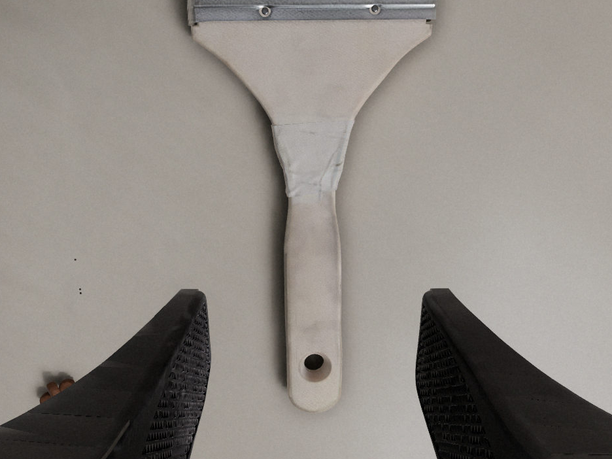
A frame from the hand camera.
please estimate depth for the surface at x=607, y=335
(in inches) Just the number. 10.0
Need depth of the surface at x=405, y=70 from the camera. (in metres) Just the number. 0.219
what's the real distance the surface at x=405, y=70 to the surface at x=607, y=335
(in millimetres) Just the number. 155
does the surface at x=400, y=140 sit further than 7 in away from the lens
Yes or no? Yes.
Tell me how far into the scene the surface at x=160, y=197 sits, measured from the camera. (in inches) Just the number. 8.7
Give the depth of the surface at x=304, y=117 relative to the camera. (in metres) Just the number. 0.209
